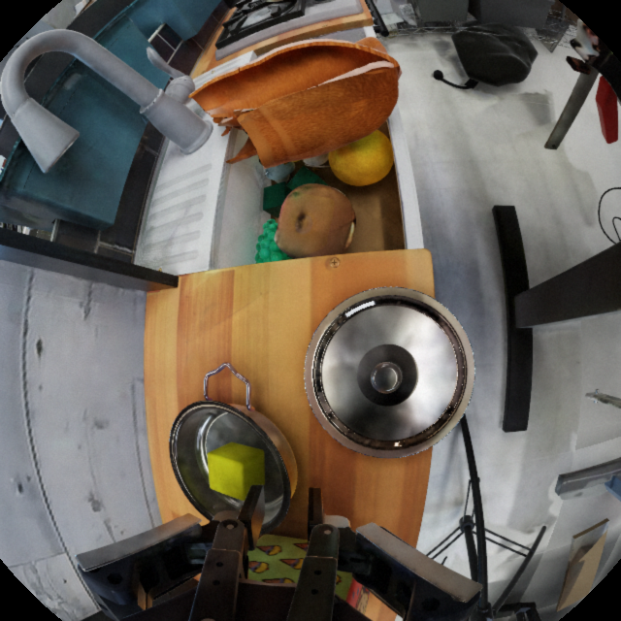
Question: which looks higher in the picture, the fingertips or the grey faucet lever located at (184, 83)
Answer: the grey faucet lever located at (184, 83)

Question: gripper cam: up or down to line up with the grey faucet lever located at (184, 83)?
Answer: up

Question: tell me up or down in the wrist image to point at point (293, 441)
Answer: up

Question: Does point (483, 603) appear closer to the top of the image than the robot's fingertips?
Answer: no

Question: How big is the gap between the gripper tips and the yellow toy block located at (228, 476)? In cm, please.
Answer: 4.0

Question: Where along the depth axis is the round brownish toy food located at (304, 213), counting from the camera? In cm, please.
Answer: 22.7

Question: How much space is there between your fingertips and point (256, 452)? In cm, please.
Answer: 4.1

